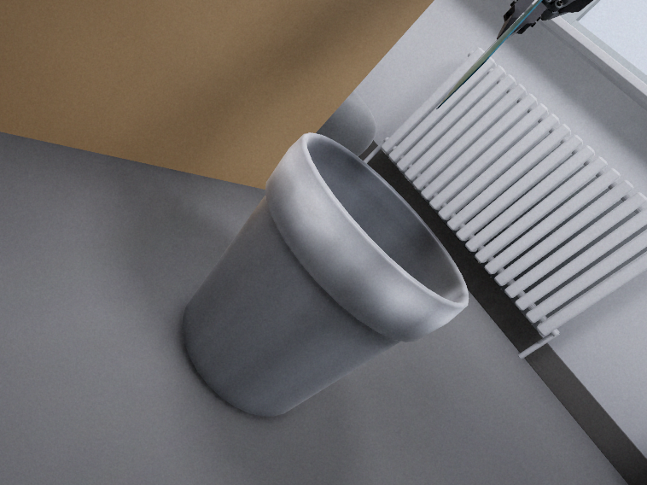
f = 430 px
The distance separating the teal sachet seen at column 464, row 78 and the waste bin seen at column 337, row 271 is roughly 0.8ft.
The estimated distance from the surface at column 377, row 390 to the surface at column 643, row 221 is 4.2ft.
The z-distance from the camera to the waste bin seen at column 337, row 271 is 1.3ft.
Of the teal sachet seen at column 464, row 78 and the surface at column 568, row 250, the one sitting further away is the surface at column 568, row 250.
